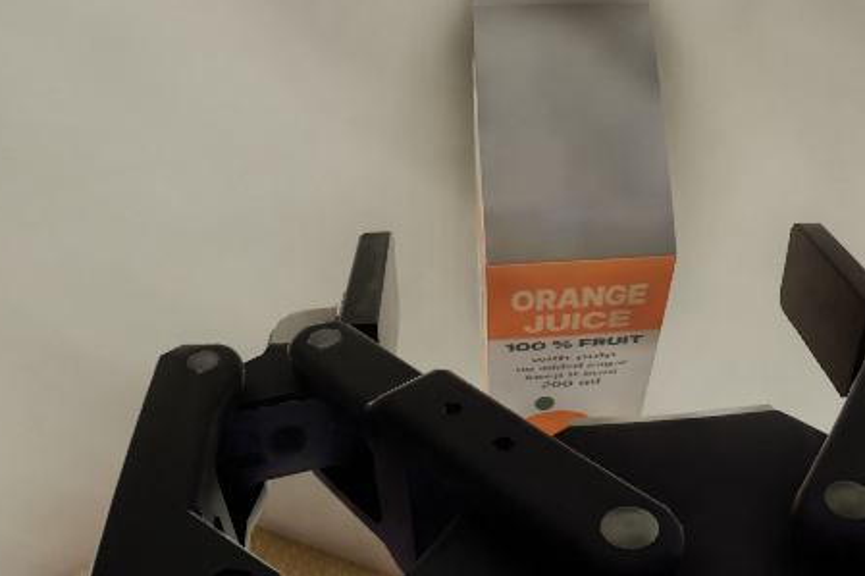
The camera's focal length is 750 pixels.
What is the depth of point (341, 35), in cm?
15.3
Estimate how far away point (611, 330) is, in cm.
15.6
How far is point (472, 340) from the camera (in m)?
0.217
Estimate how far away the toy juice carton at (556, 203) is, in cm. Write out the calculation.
Actual span: about 3.8 cm
Edge pixels: (475, 206), (672, 201)
Span in pixels = sqrt((672 - 475)^2 + (206 - 201)^2) = 197 px
Depth = focal length * actual span / span in pixels = 750 * 3.8 / 197 = 14.5 cm
